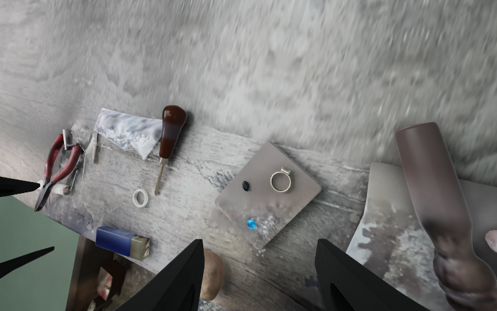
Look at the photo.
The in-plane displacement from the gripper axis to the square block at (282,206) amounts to 0.023 m right and 0.029 m down.
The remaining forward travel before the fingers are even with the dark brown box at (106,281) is 0.186 m.
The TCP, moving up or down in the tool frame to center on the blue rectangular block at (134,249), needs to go 0.109 m down.
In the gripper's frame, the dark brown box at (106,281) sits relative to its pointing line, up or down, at 0.267 m down.
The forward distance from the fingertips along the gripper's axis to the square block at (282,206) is 0.073 m.
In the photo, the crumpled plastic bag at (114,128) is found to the left of the gripper.
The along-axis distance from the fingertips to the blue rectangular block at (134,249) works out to 0.106 m.
